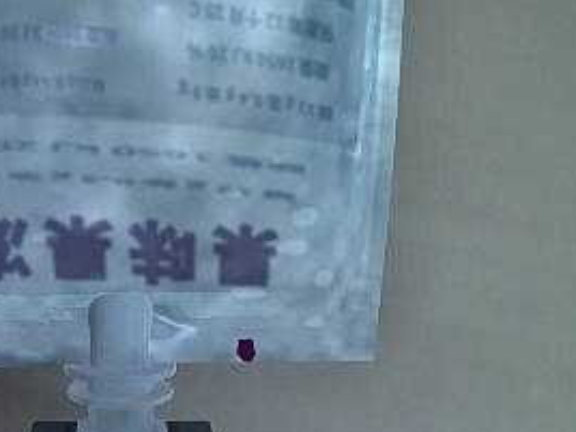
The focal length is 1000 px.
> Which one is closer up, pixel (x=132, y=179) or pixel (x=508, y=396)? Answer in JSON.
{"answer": "pixel (x=132, y=179)"}
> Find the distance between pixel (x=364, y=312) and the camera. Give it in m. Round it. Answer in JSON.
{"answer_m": 0.16}
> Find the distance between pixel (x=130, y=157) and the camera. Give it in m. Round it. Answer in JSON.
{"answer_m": 0.13}
